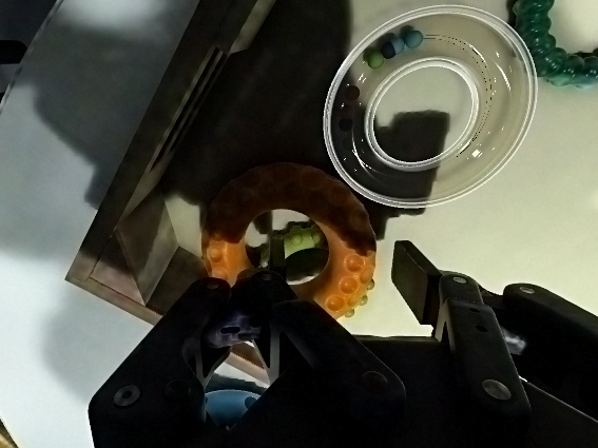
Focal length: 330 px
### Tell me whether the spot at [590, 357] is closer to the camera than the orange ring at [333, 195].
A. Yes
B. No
A

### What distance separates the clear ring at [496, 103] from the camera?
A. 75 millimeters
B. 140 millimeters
B

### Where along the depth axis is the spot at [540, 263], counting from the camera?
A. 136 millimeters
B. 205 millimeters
B

